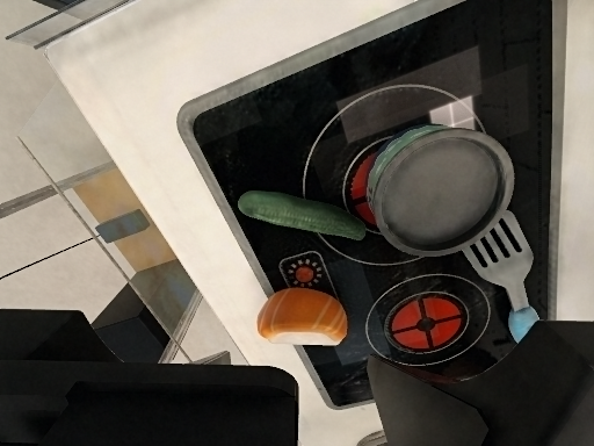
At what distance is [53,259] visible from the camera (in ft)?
3.321

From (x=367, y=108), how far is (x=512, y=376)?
127 mm

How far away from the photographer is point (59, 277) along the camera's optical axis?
104.6 cm

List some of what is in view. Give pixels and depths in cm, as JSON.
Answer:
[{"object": "spatula", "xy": [514, 266], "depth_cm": 17.0}, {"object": "green vegetable", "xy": [251, 203], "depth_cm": 15.2}]

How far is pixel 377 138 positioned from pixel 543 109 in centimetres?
8.5

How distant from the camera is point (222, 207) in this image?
0.171m

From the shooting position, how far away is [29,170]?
868 mm

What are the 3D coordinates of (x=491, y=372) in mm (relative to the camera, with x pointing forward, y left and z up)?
(62, -43, -33)

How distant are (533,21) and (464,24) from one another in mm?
31

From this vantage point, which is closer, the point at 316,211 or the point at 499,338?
the point at 316,211

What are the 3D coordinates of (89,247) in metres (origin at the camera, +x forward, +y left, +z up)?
(0.989, 0.733, -0.088)

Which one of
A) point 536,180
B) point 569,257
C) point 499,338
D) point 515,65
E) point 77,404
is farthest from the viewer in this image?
point 499,338

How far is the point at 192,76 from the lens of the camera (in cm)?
14.4

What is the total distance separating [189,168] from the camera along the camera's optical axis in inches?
6.50

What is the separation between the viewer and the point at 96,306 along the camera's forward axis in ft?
3.629

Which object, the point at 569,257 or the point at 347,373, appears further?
the point at 347,373

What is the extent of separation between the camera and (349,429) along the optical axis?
279 millimetres

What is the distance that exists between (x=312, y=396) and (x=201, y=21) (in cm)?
29.0
